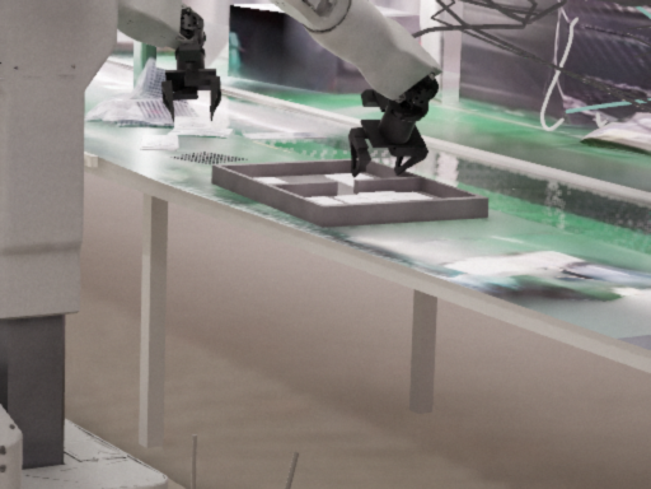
**Question:** Judging from the image, how far is point <42, 115> from point <164, 307>, in feet? Round it.
**Answer:** Around 4 feet.

**Question:** Judging from the image, how far is point <168, 41> from point <345, 29>, in feet? Round it.
**Answer:** Around 4 feet.

**Question:** Judging from the image, how far is the dotted square sheet at <212, 158> from point <219, 166>, in feet? Round it.
**Answer:** Around 1 foot.

**Question:** Judging from the image, how far is point <153, 3> from point <176, 191>, in feet? Round it.
**Answer:** Around 2 feet.

**Question:** Point <168, 41> is less than 6.6 feet from camera, true? Return a boolean.
**Answer:** False

